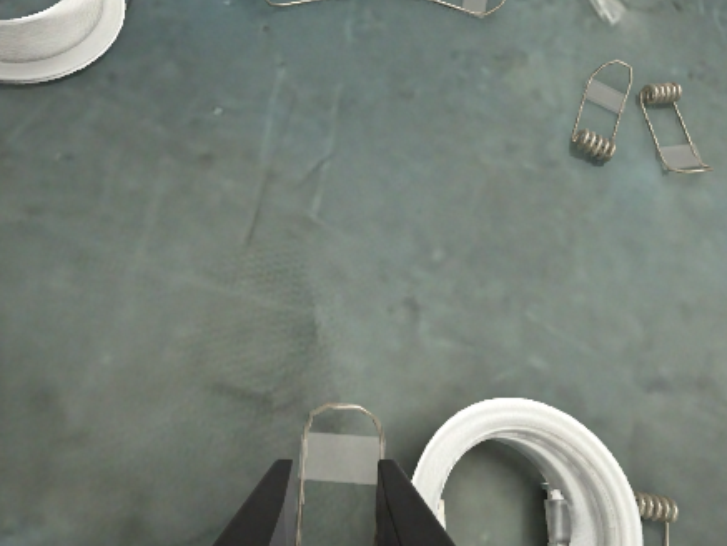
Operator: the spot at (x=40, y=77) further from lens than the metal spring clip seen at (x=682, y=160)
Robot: no
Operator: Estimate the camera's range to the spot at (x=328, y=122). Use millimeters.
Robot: 189
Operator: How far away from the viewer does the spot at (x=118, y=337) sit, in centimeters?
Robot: 15.2
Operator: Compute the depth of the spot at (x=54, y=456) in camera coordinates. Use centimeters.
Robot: 13.9
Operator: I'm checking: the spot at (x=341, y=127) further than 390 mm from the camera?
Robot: no
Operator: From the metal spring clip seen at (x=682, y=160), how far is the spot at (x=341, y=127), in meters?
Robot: 0.128
